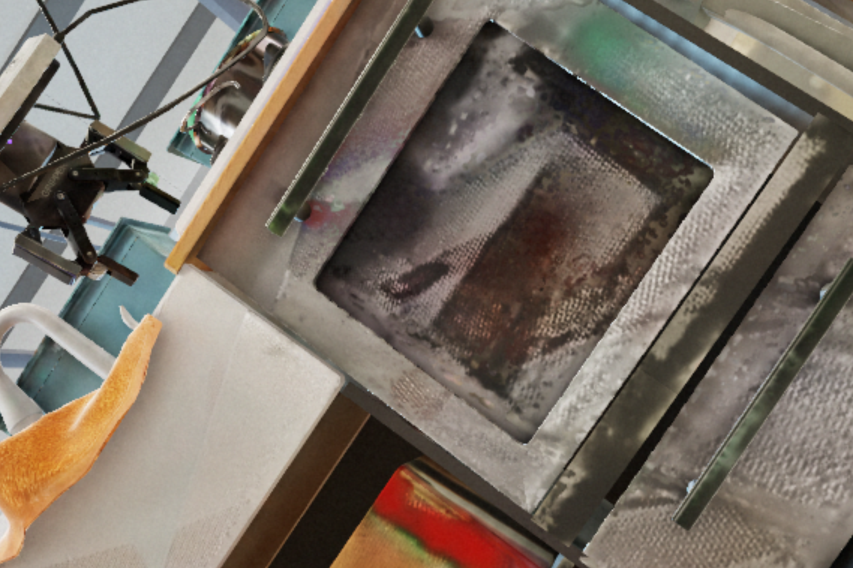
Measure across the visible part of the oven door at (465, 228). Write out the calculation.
Actual size: about 31.5 cm
Edge pixels: (358, 382), (617, 13)
Size in pixels = sqrt((617 - 358)^2 + (382 - 13)^2) = 451 px
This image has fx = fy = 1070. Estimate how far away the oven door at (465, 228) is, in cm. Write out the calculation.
Depth = focal length * actual size / size in pixels = 1070 * 31.5 / 451 = 74.7 cm
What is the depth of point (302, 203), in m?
0.747
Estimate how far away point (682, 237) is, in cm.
72.5
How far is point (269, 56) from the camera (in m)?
0.810
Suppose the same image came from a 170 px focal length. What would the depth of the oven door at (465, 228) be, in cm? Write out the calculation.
Depth = focal length * actual size / size in pixels = 170 * 31.5 / 451 = 11.9 cm
